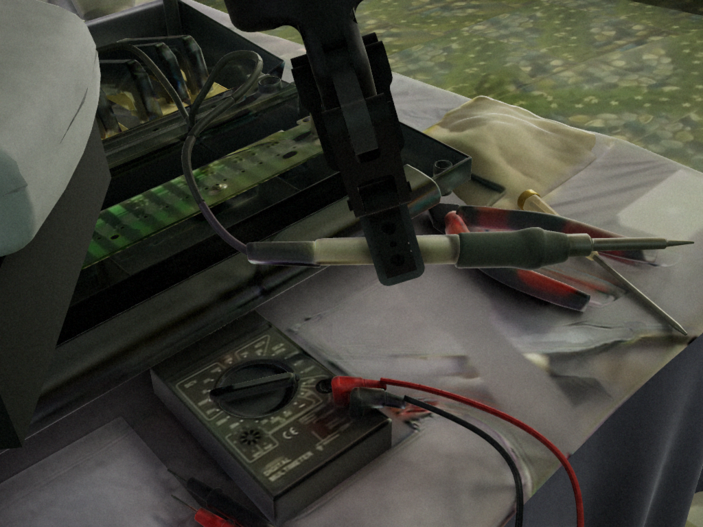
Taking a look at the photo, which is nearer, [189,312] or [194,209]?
[189,312]

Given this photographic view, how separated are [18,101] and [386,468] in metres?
0.270

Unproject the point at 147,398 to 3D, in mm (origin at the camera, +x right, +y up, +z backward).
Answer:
(-102, -67, -409)

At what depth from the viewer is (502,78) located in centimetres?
227.3

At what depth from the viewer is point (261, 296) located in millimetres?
412

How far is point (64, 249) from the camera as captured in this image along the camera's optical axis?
6.40 inches

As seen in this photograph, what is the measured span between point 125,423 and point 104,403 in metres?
0.020

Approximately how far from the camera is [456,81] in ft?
7.473

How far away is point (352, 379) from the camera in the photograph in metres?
0.368

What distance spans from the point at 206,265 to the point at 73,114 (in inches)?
11.82

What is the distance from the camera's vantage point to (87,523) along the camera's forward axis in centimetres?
34.8

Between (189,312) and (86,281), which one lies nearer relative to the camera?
(189,312)

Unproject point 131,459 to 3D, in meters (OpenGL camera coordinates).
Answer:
(-0.101, -0.090, -0.377)

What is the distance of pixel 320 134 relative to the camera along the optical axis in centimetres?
34.2

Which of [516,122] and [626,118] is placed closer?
[516,122]

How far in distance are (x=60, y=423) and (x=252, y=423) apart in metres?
0.103

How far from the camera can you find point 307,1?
0.997 feet
